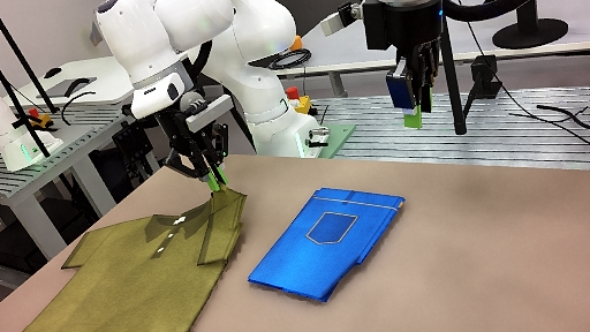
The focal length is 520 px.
The distance from the camera to the polo shirt at pixel (x=114, y=264) is 94.1 cm.
The distance from the camera to the blue trousers at pixel (x=332, y=216) is 84.1 cm.
The distance from the camera to pixel (x=286, y=32) is 114.5 cm.
The distance from the camera to pixel (x=508, y=127) is 120.4 cm.
The distance from the camera to pixel (x=52, y=256) is 198.4 cm.
The distance from the camera to pixel (x=42, y=288) is 95.6 cm.
The estimated depth of pixel (x=250, y=246) from the camera is 87.1 cm.
Compared with pixel (x=436, y=296), pixel (x=363, y=210) is farther from the lens by 17.1 cm.
